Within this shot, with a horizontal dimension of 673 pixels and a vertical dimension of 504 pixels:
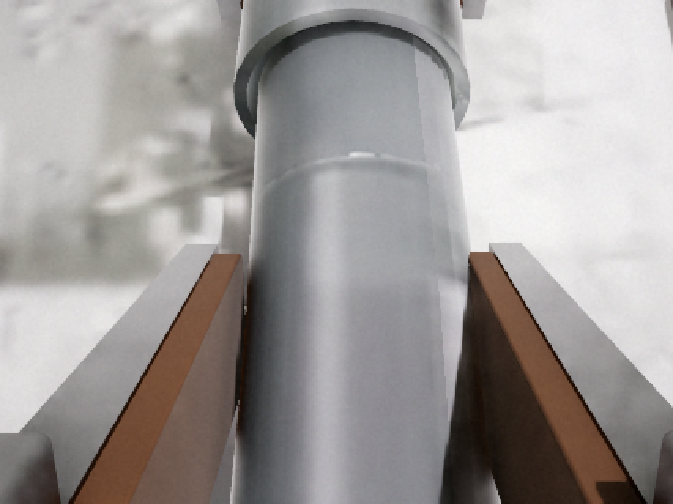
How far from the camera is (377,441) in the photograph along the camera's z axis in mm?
61

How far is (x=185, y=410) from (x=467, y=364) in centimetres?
2.9

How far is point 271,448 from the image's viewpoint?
0.211ft

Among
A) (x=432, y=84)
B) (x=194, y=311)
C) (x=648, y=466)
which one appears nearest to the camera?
(x=648, y=466)

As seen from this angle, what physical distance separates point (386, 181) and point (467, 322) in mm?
17

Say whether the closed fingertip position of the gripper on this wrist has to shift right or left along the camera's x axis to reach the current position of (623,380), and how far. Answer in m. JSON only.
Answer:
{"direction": "right", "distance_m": 0.019}

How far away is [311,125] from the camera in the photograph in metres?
0.082

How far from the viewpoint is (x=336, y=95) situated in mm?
83

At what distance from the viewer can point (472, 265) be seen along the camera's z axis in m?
0.077

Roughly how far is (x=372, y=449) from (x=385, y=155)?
3.3cm

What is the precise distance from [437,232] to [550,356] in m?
0.023

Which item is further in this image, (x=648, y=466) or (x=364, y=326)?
(x=364, y=326)

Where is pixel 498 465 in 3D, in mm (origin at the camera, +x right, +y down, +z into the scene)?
(14, 19, 63)

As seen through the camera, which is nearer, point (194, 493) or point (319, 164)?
point (194, 493)

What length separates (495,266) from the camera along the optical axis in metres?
0.076

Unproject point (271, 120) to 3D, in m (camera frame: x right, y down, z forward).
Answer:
(-0.008, -0.016, 0.088)

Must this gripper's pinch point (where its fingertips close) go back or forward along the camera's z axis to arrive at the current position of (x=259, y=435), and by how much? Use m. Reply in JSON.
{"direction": "back", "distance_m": 0.018}

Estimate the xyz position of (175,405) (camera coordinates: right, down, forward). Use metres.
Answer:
(-0.011, 0.011, 0.051)

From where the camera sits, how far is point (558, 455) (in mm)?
45

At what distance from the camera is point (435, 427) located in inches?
2.50

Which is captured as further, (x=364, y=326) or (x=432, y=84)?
(x=432, y=84)

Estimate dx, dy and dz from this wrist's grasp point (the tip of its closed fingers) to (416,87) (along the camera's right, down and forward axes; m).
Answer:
(0.008, -0.027, 0.002)

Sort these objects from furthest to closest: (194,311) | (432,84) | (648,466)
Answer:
(432,84) → (194,311) → (648,466)

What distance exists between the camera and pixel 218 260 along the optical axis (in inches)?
3.11

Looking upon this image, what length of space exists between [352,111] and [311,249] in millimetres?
19

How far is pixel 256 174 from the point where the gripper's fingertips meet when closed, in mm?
21
